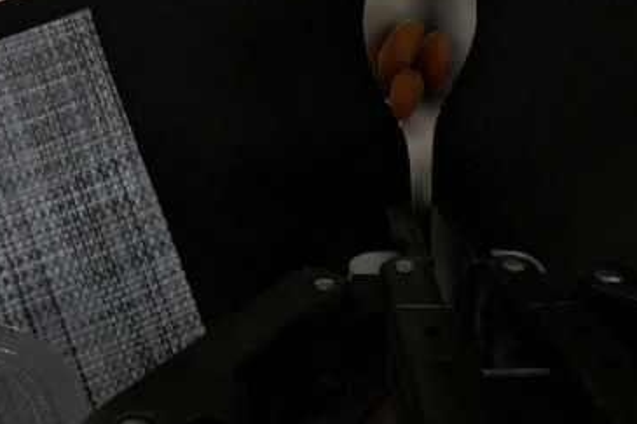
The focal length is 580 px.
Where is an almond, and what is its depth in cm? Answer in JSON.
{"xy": [390, 61], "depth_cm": 16.8}
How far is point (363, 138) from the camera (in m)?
0.18
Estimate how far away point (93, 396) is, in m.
0.17
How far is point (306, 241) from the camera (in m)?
0.18
